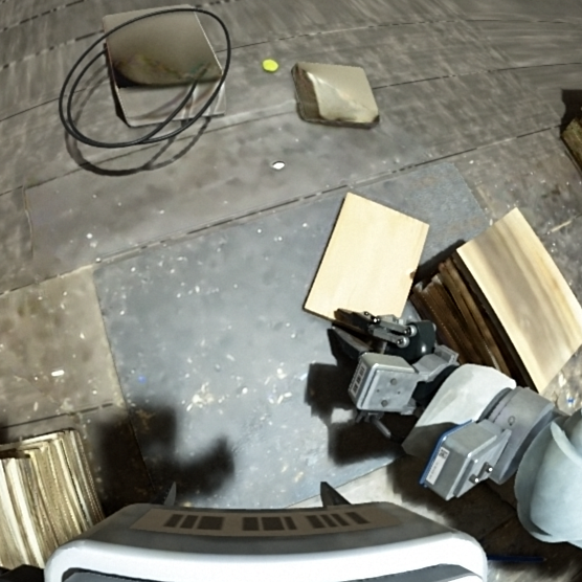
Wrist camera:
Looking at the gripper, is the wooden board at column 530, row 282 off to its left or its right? right
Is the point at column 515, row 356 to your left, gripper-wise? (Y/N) N
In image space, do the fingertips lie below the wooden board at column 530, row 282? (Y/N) Y
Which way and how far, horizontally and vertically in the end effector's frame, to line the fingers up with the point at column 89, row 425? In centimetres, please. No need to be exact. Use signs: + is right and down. (-19, 11)
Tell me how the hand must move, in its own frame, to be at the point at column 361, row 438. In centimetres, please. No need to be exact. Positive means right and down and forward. (13, 11, 25)
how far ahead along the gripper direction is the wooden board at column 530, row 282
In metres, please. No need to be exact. 0.19
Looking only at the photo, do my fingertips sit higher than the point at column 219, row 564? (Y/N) Y
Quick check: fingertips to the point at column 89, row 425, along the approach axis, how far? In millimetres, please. 276
